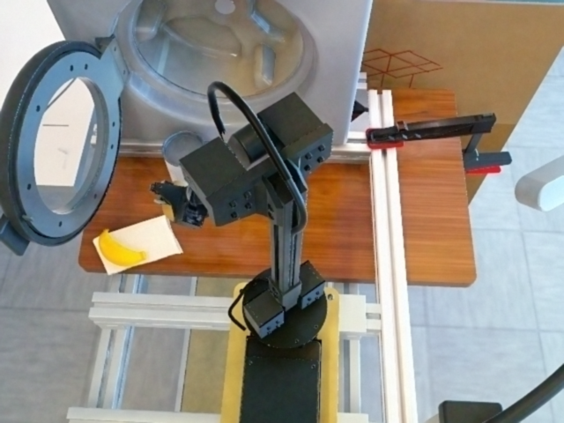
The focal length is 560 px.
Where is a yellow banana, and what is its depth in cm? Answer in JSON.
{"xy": [123, 253], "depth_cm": 82.2}
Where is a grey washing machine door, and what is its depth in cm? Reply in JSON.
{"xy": [82, 97], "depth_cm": 68.8}
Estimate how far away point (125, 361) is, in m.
0.819
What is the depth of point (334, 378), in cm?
71.0
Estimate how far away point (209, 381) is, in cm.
135.3
